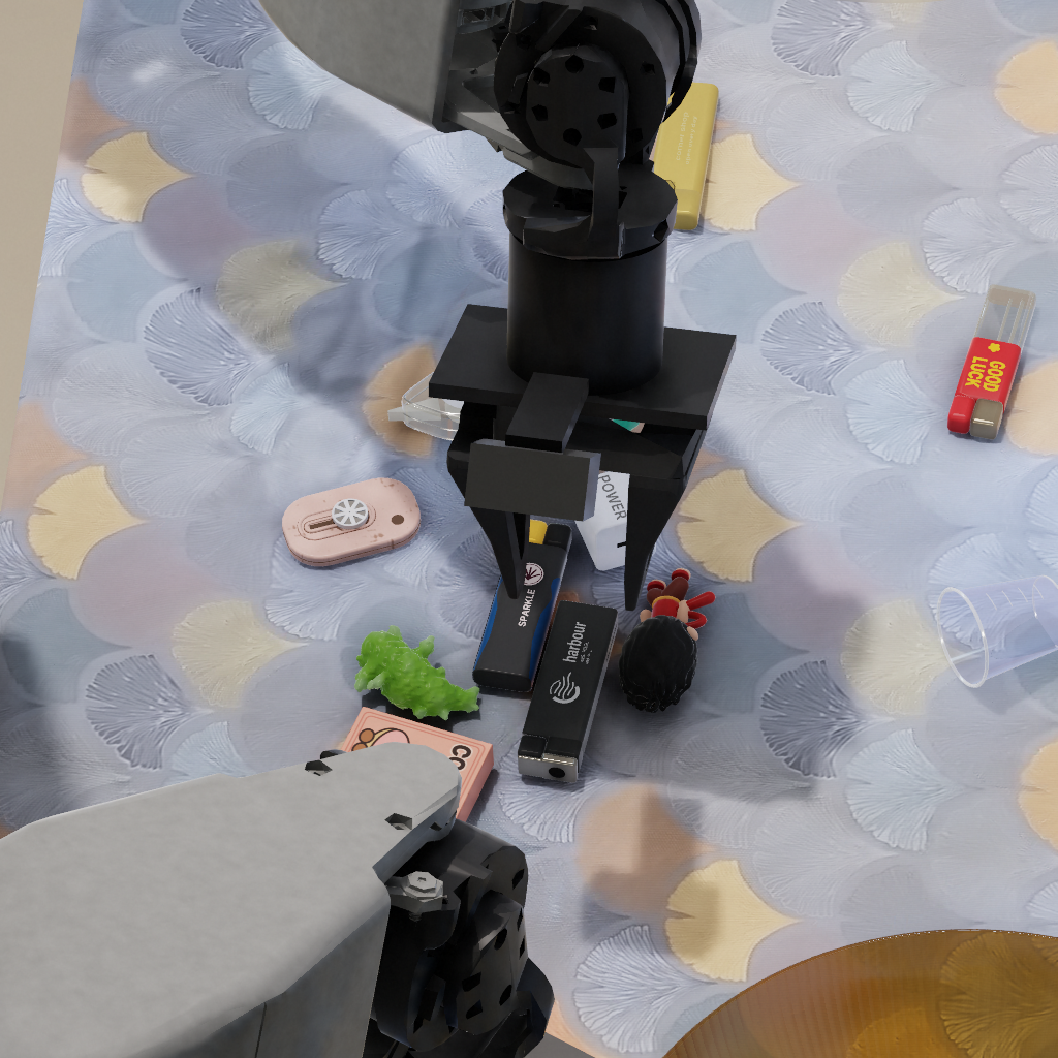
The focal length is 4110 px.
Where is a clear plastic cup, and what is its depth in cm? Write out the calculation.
Position in the image: (1000, 622)
Edges: (994, 583), (1005, 671)
Size in the image = √((1005 − 994)² + (671 − 583)²) = 89 px
True size ≈ 3.4 cm
Distance = focal length × true size ÷ size in the image = 4110 × 3.4 ÷ 89 = 157.0 cm
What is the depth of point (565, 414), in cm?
143.5
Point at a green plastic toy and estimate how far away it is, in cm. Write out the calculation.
Position in the image: (404, 682)
Edges: (360, 648), (477, 699)
Size in the image = √((477 − 360)² + (699 − 648)²) = 128 px
True size ≈ 5.0 cm
Distance = focal length × true size ÷ size in the image = 4110 × 5.0 ÷ 128 = 160.5 cm
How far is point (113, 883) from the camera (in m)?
1.035
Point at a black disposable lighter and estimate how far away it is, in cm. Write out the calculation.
Position in the image: (565, 655)
Edges: (536, 682), (598, 699)
Size in the image = √((598 − 536)² + (699 − 682)²) = 64 px
True size ≈ 2.5 cm
Distance = focal length × true size ÷ size in the image = 4110 × 2.5 ÷ 64 = 160.5 cm
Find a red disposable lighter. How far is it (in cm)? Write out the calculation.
Position in the image: (998, 319)
Edges: (967, 353), (1016, 369)
Size in the image = √((1016 − 967)² + (369 − 353)²) = 52 px
True size ≈ 2.1 cm
Distance = focal length × true size ÷ size in the image = 4110 × 2.1 ÷ 52 = 166.0 cm
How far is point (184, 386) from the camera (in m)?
1.716
